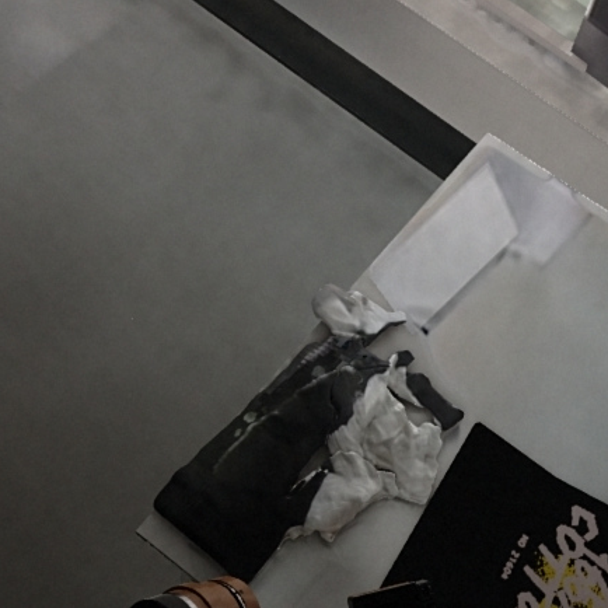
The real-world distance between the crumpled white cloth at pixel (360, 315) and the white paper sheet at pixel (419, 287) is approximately 16 centimeters.
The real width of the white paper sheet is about 16 centimeters.
